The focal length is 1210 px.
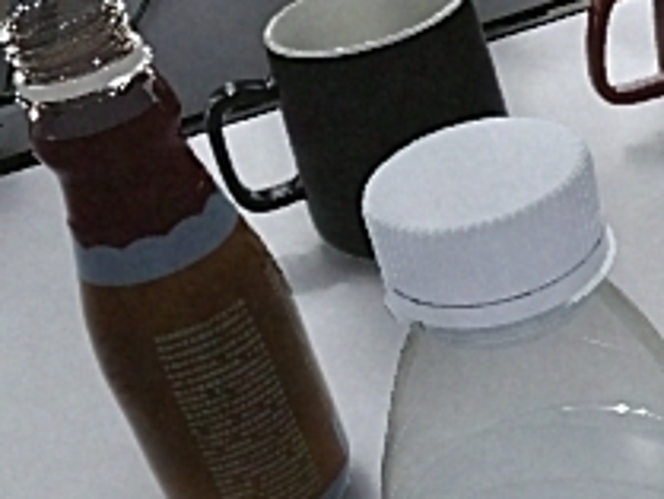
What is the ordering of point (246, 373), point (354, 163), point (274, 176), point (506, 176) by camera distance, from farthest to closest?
point (274, 176), point (354, 163), point (246, 373), point (506, 176)

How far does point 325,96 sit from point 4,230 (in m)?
0.23

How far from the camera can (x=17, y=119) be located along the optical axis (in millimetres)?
763

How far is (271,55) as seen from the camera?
47.5 centimetres

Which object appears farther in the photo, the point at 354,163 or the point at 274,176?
the point at 274,176

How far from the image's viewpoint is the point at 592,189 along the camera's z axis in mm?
154

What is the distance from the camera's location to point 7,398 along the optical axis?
489 millimetres

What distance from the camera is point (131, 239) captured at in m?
0.32

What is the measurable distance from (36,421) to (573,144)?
35.2 centimetres

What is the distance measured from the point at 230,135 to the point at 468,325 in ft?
1.66

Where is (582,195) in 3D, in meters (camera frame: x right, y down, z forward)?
(0.032, -0.007, 0.151)

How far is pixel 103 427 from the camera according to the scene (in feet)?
1.49

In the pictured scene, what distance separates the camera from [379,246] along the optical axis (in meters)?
0.16

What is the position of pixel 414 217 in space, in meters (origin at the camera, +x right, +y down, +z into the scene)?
(0.010, -0.004, 0.152)

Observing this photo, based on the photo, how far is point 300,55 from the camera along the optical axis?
458 millimetres

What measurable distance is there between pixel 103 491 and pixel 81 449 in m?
0.03

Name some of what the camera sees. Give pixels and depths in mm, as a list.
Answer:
- black mug (414, 74): 452 mm
- brown drink bottle (239, 348): 335 mm
